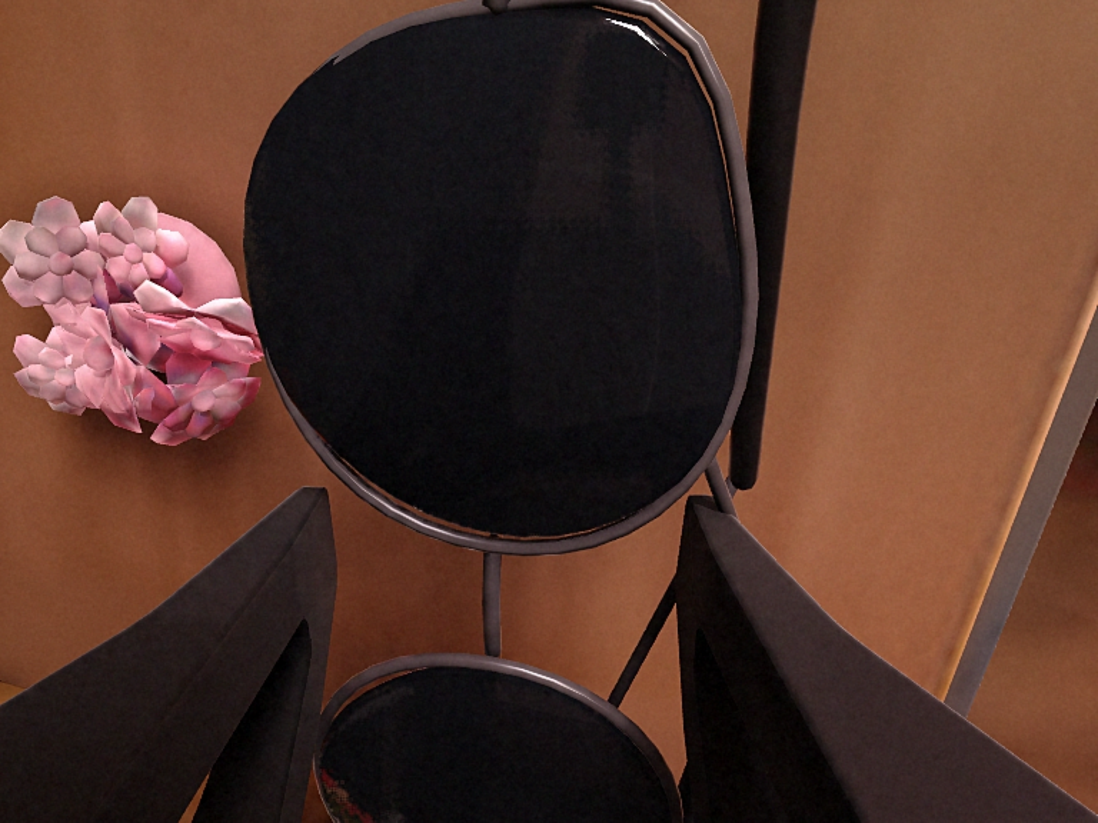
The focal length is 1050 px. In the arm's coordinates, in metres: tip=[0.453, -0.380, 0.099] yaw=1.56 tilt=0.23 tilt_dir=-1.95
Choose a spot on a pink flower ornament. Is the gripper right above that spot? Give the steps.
Pink flower ornament: at (122, 280)
Going straight down, the gripper lands at: (600, 308)
Error right in the image ≈ -0.071 m
Error up in the image ≈ 0.005 m
Image right, in the arm's axes = (cos(yaw), sin(yaw)) = (cos(1.56), sin(1.56)) = (0.011, 1.000)
Image up, in the arm's axes = (-sin(yaw), cos(yaw)) = (-1.000, 0.011)
Move = error right × image right + error up × image up = -0.071 × (0.011, 1.000) + 0.005 × (-1.000, 0.011) = (-0.006, -0.071) m
Target = tip + move = (0.453, -0.380) + (-0.006, -0.071) = (0.447, -0.451) m
Distance to move = √((-0.006)² + (-0.071)²) = 0.071 m
Lined up (within 0.02 m)? 0.071 ≥ 0.02, so no
